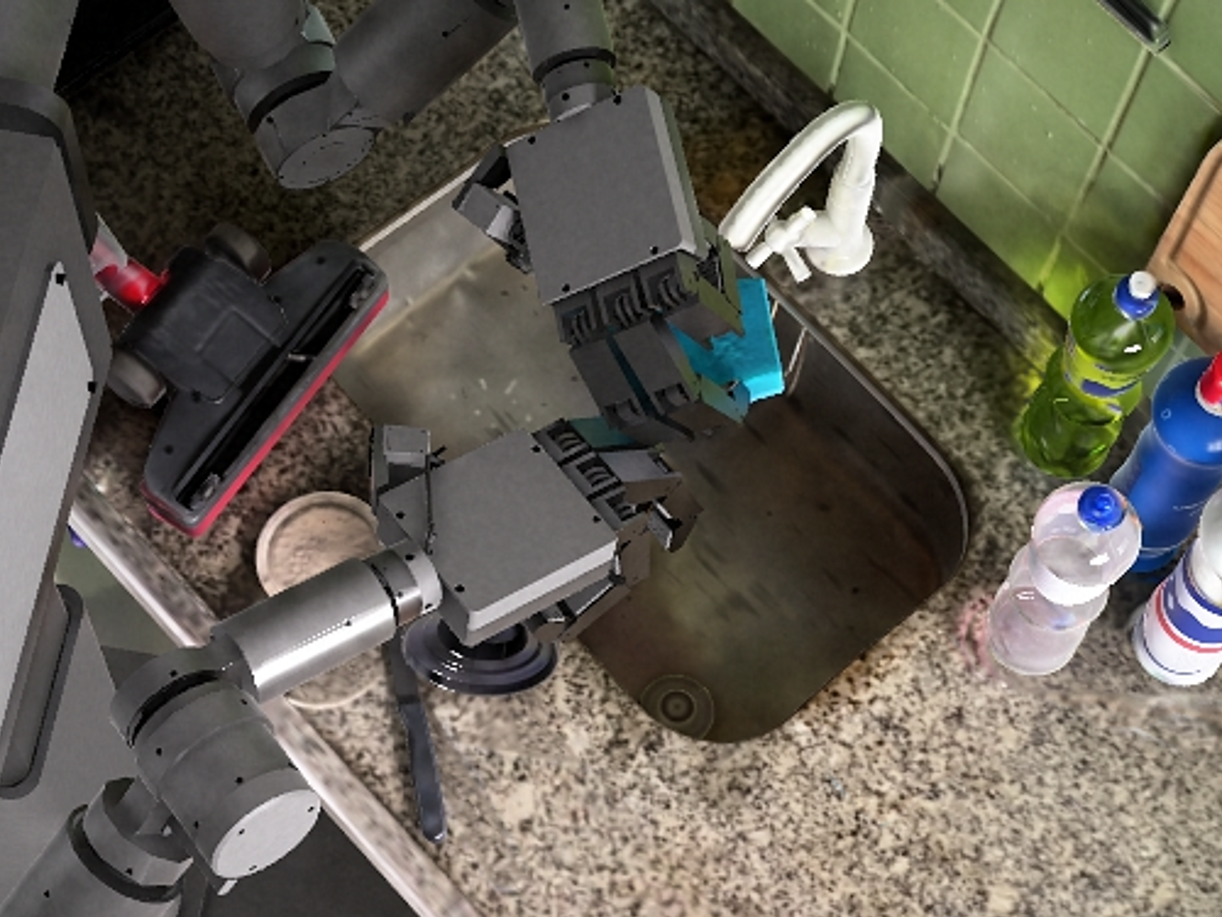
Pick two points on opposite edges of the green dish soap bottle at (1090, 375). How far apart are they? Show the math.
Real size ~ 6.3 cm
Edge pixels: (1051, 355), (1138, 399)
Apparent size = sqrt((1138 - 1051)**2 + (399 - 355)**2) = 97 px
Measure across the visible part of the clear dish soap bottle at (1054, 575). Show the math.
Real size ~ 6.3 cm
Edge pixels: (1016, 555), (1105, 603)
Apparent size = sqrt((1105 - 1016)**2 + (603 - 555)**2) = 101 px
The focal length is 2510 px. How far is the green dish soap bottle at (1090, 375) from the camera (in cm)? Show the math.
Distance from the camera = focal length * real size / apparent size = 2510 * 6.3 / 97 = 163.0 cm
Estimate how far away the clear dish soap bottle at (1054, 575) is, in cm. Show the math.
Distance from the camera = focal length * real size / apparent size = 2510 * 6.3 / 101 = 156.6 cm
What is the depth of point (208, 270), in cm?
170.2
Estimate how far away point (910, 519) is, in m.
1.85
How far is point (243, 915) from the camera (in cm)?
212.5
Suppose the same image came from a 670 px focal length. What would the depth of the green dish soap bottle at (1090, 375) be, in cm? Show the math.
Distance from the camera = focal length * real size / apparent size = 670 * 6.3 / 97 = 43.5 cm
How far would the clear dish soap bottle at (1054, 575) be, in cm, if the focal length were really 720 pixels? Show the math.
Distance from the camera = focal length * real size / apparent size = 720 * 6.3 / 101 = 44.9 cm
